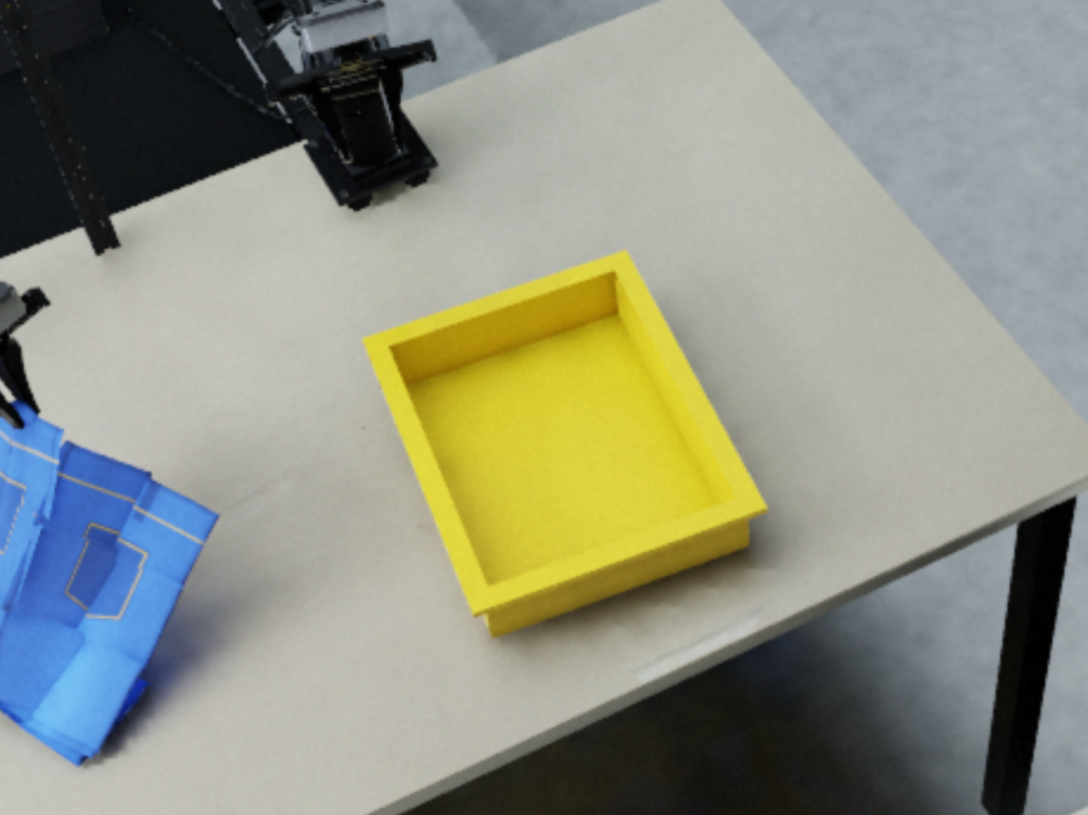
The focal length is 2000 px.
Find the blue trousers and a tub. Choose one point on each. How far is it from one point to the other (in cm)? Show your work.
Blue trousers: pixel (10, 586), depth ~ 184.0 cm
Tub: pixel (589, 451), depth ~ 201.4 cm
Gap in the image plane ~ 54.7 cm
Depth gap = 201.4 - 184.0 = 17.4 cm
Straight-line distance = sqrt(gap in the image plane**2 + depth gap**2) = sqrt(54.7**2 + 17.4**2) = 57.4 cm
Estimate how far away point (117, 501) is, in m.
1.859
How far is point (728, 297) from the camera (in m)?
2.134
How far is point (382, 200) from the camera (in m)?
2.282
